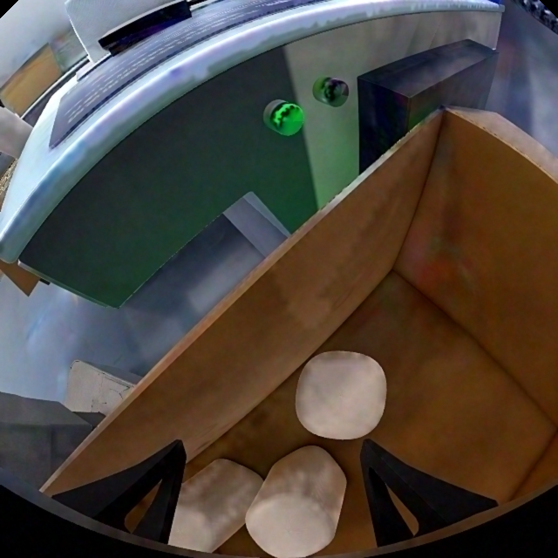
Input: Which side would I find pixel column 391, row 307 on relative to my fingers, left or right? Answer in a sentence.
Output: To bring the tool in line with pixel column 391, row 307, nudge it right.
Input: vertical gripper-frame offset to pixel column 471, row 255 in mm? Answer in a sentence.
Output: Looking through the wrist camera, the vertical separation between the gripper's forward line and pixel column 471, row 255 is 85 mm up.
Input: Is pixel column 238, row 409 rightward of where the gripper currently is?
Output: No
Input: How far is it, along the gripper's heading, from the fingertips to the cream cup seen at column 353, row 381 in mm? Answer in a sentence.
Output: Ignoring sideways offset, the cream cup seen at column 353, row 381 is ahead of the fingertips along the tool axis by 111 mm.
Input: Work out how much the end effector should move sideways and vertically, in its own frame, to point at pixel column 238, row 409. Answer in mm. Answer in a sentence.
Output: Aligning the claw with pixel column 238, row 409 in gripper coordinates takes 49 mm left and 121 mm down.
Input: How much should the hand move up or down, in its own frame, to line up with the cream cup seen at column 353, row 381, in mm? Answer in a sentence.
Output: The TCP, moving up or down in the gripper frame to center on the cream cup seen at column 353, row 381, needs to go 30 mm down.
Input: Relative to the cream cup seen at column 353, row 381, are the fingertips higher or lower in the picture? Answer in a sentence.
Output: In the picture, the fingertips appear lower than the cream cup seen at column 353, row 381.
